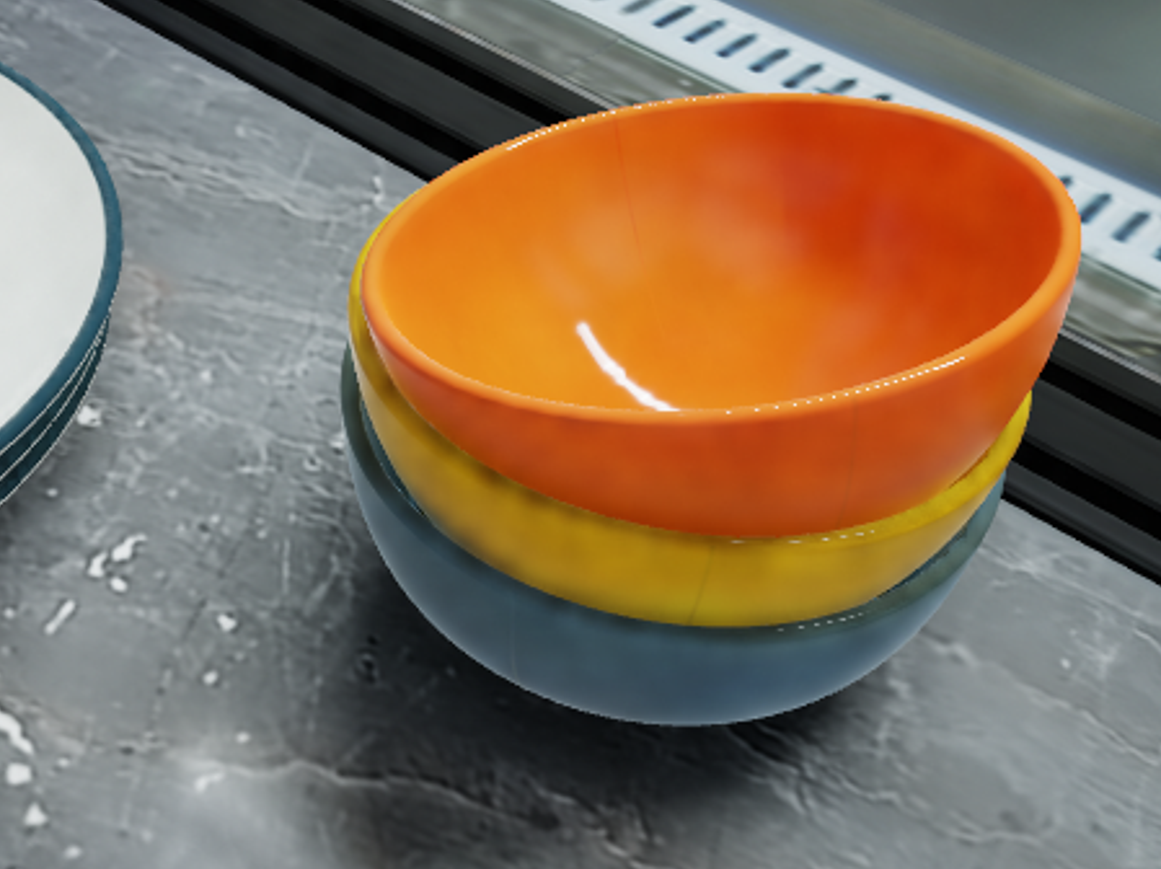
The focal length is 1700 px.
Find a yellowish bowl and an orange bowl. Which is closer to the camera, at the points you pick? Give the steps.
Yellowish bowl: at (482, 500), depth ≈ 24.7 cm
Orange bowl: at (564, 311), depth ≈ 31.5 cm
Comparison: 24.7 < 31.5
Closer to the camera: yellowish bowl
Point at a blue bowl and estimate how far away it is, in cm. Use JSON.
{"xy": [696, 678], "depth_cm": 26.0}
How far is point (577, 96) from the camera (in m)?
0.45
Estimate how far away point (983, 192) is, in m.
0.29
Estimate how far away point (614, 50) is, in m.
0.47
